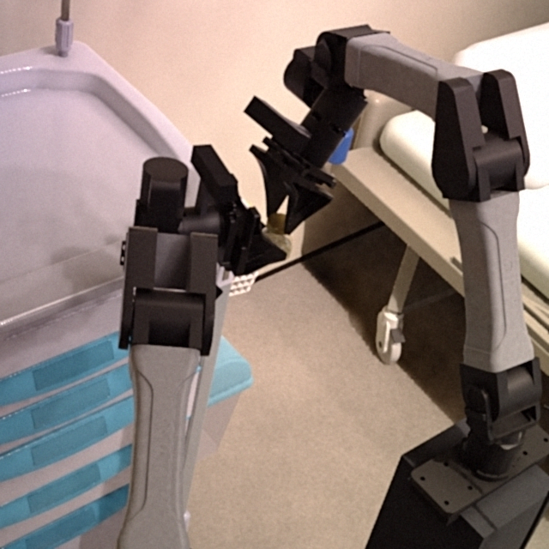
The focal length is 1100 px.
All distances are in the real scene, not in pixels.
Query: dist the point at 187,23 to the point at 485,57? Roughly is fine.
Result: 74 cm
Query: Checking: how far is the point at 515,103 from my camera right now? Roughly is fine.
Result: 119 cm
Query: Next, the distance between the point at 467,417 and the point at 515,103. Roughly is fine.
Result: 36 cm
